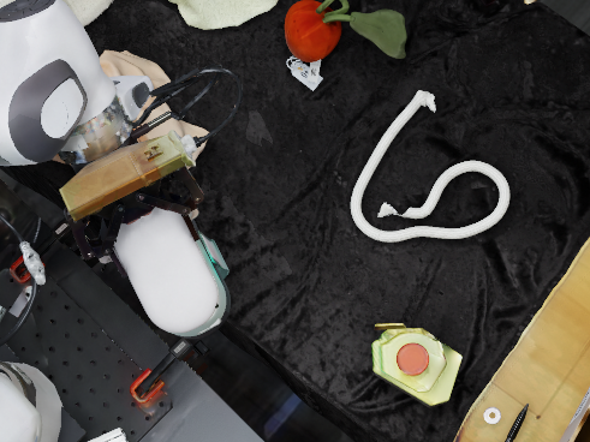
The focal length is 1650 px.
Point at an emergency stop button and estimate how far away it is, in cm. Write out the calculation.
Position in the image: (419, 359)
Edge pixels: (376, 338), (453, 385)
Size in pixels = sqrt((453 - 376)^2 + (385 - 338)^2) = 90 px
Real size ≈ 11.3 cm
Depth = focal length * real size / size in pixels = 1650 * 11.3 / 90 = 207.2 cm
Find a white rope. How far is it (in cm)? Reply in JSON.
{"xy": [362, 225], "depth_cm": 216.0}
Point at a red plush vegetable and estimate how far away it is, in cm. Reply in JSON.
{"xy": [308, 18], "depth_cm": 215.6}
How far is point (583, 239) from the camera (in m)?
2.16
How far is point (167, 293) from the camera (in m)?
1.86
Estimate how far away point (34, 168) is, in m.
2.20
